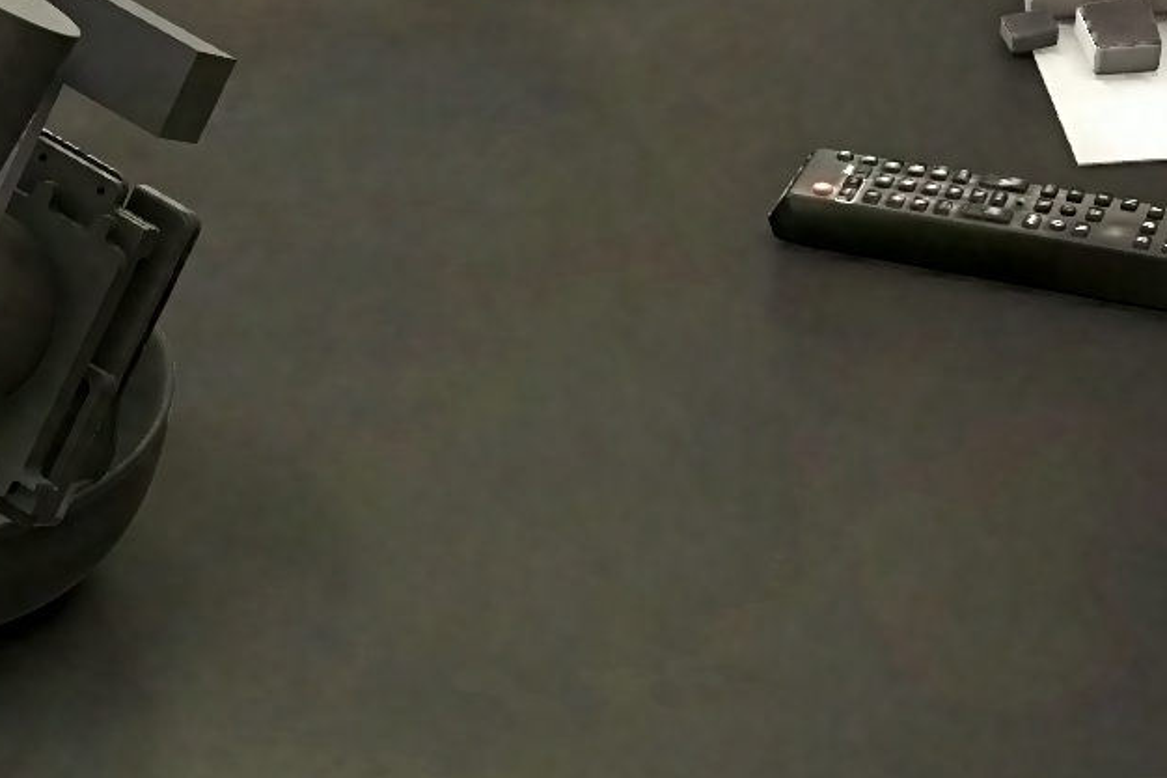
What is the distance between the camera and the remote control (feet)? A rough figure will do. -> 4 ft
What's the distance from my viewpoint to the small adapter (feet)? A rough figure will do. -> 5 ft
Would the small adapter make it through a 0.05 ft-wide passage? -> No
